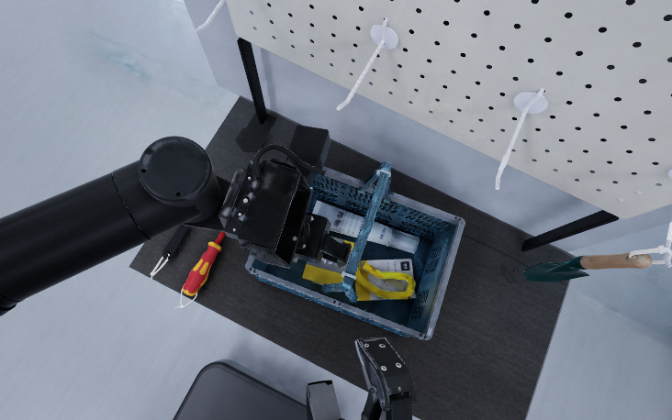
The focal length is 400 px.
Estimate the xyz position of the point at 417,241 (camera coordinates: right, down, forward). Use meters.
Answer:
(0.149, 0.058, 0.733)

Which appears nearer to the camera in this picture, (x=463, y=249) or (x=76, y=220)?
(x=76, y=220)

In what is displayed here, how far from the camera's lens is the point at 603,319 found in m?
1.623

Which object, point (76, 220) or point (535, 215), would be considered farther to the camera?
point (535, 215)

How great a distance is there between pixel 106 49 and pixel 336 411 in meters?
1.991

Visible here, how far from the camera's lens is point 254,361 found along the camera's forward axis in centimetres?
149.9

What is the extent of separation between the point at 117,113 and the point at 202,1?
1.355 meters

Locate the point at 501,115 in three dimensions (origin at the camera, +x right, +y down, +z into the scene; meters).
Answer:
(0.192, -0.110, 0.464)

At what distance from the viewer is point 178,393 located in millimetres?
1454

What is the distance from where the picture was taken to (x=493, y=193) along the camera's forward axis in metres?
0.720

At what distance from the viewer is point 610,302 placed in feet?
5.395

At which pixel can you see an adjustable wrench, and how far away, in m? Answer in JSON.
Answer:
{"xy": [175, 244], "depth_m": 0.740}

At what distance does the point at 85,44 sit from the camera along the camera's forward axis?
5.957 ft

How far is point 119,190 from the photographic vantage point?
1.190ft

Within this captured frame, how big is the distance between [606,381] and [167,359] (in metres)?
1.683

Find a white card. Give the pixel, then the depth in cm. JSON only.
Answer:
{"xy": [386, 266], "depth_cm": 72.4}

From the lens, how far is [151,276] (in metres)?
0.732

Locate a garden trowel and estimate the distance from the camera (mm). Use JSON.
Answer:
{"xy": [632, 262], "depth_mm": 430}

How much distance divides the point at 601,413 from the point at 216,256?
63.60 inches

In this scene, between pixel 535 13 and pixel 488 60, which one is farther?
pixel 488 60
